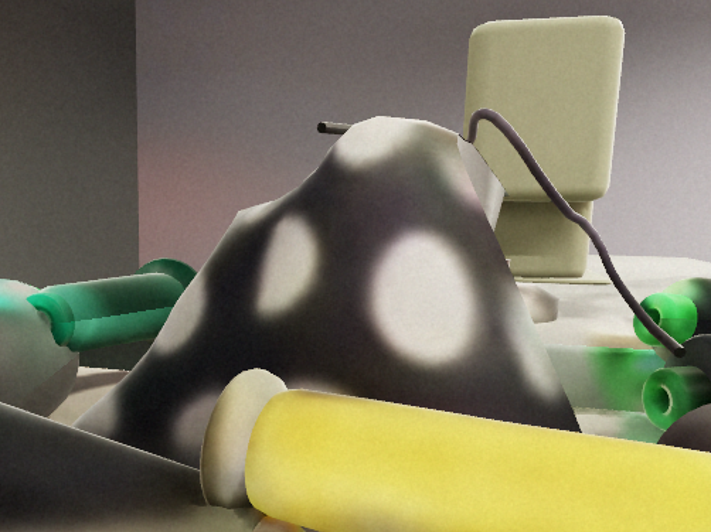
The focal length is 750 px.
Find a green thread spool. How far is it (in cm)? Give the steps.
Position in the image: (99, 302)
Edge pixels: (109, 278), (125, 343)
Span in the image = √((125 - 109)² + (343 - 278)²) = 67 px
Actual span ≈ 3.2 cm
Depth = focal length · actual span / span in the image = 750 · 3.2 / 67 = 35.8 cm
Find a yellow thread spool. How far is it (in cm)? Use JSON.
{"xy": [472, 507], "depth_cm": 13.7}
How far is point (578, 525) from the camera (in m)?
0.129
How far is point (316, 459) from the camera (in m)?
0.151
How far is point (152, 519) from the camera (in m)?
0.165
